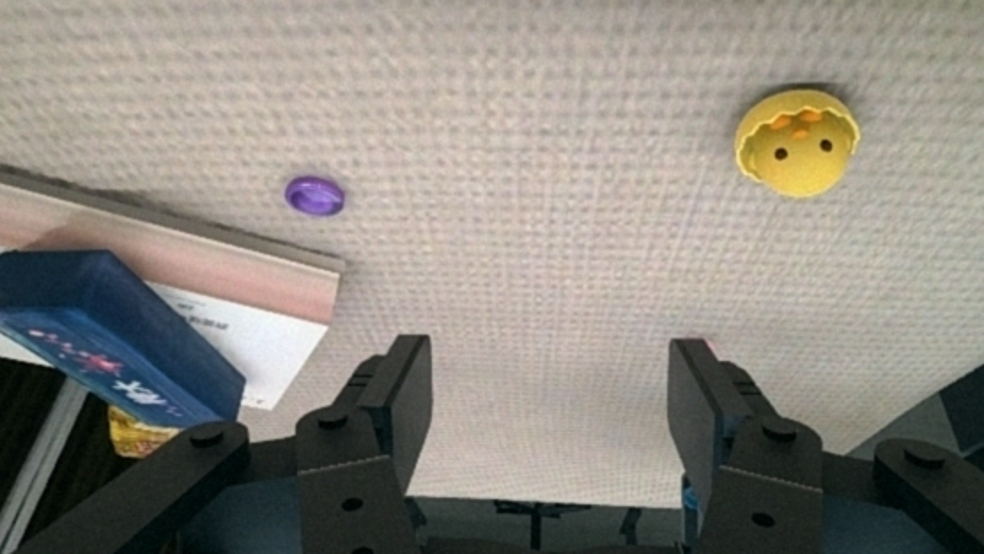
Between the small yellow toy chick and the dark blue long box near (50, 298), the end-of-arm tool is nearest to the small yellow toy chick.
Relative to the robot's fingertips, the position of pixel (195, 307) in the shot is higher.
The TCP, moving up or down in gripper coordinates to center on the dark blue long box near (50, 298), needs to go 30 mm down.
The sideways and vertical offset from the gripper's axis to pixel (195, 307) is 190 mm left and 54 mm down.
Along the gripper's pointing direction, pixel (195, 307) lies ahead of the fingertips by 190 mm.
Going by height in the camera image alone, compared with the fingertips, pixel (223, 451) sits lower.
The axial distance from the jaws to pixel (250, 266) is 198 mm.
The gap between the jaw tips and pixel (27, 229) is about 299 mm.
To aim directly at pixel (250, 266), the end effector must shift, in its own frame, down.
